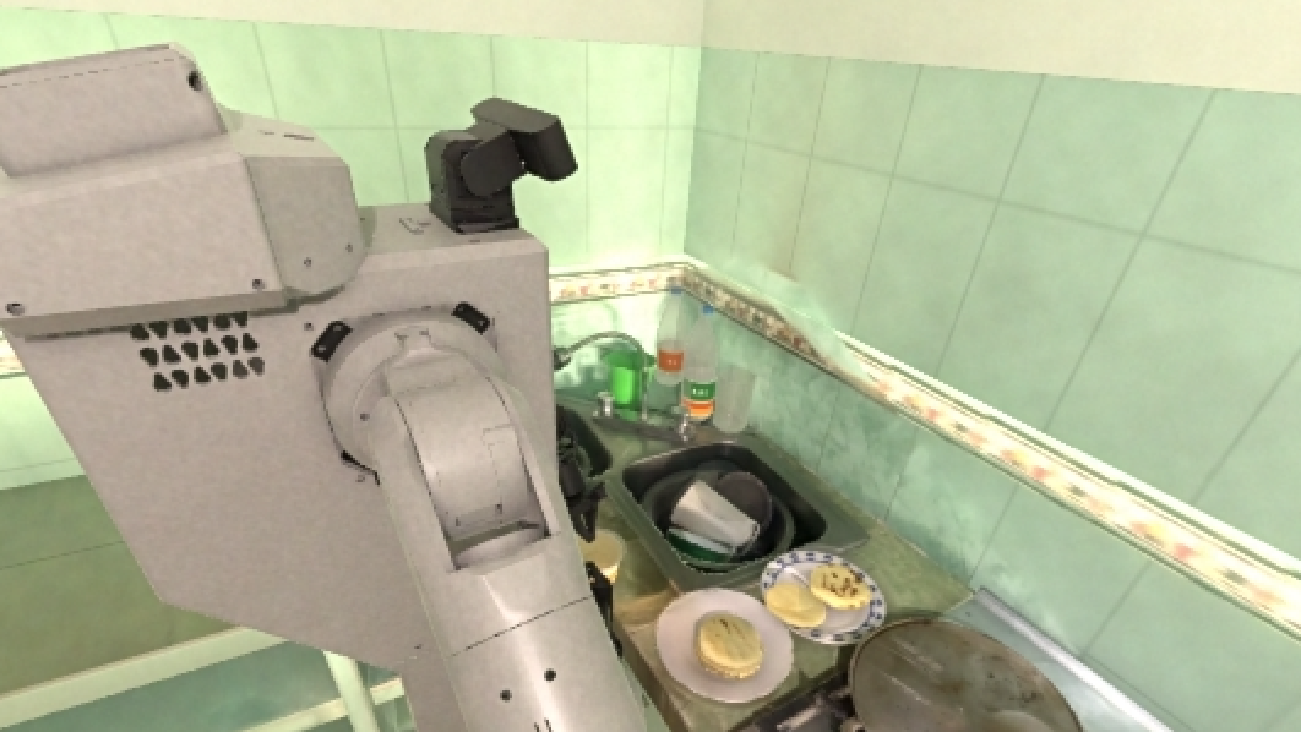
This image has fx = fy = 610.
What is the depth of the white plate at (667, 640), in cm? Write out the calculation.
Actual span ≈ 21.9 cm
Opposite edges: (661, 613), (786, 676)
Apparent span = sqrt((786 - 661)^2 + (676 - 613)^2) = 140 px
Distance from the camera = focal length * actual span / apparent span = 610 * 21.9 / 140 = 95.4 cm
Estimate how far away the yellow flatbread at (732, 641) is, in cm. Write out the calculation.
Actual span ≈ 9.8 cm
Opposite edges: (698, 641), (761, 641)
Apparent span = 761 - 698 = 63 px
Distance from the camera = focal length * actual span / apparent span = 610 * 9.8 / 63 = 94.9 cm
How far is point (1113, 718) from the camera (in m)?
0.92
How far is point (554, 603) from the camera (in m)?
0.41
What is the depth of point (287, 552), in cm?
57.4
